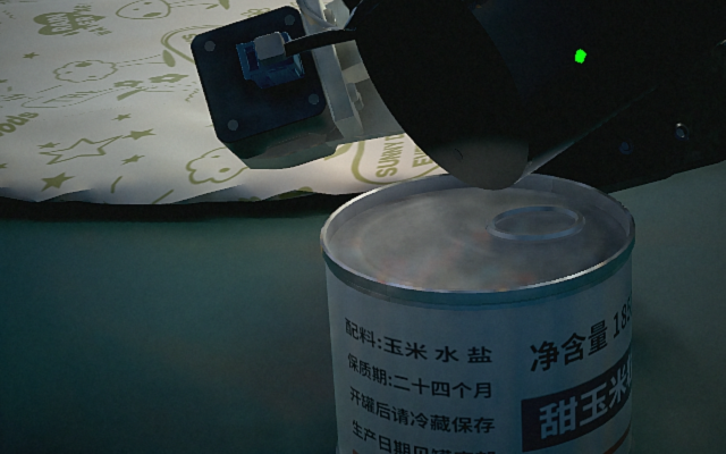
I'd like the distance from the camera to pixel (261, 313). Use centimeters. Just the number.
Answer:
50.8
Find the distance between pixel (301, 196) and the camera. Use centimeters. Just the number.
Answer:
59.5
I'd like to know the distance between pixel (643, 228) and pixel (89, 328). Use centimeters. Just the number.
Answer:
18.2
